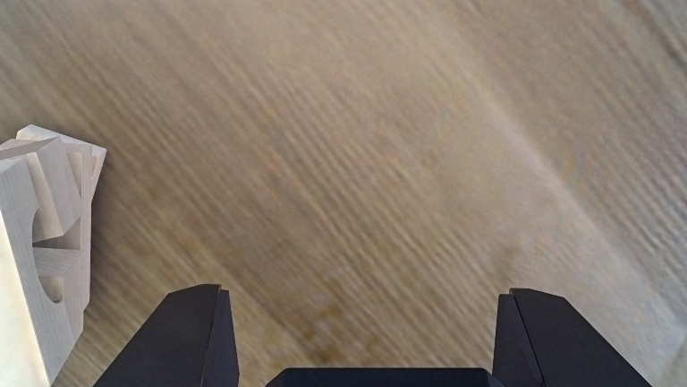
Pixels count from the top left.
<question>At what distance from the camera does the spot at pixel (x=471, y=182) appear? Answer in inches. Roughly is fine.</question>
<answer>13 in</answer>
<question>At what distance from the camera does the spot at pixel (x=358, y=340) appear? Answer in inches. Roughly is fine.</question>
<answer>13 in</answer>
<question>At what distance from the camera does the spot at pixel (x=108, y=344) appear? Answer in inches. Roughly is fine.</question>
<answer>13 in</answer>
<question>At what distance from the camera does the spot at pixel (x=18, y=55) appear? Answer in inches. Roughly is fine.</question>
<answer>12 in</answer>
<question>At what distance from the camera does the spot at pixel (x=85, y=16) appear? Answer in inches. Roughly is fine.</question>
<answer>12 in</answer>
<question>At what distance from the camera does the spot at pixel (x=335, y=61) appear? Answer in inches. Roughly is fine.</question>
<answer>12 in</answer>
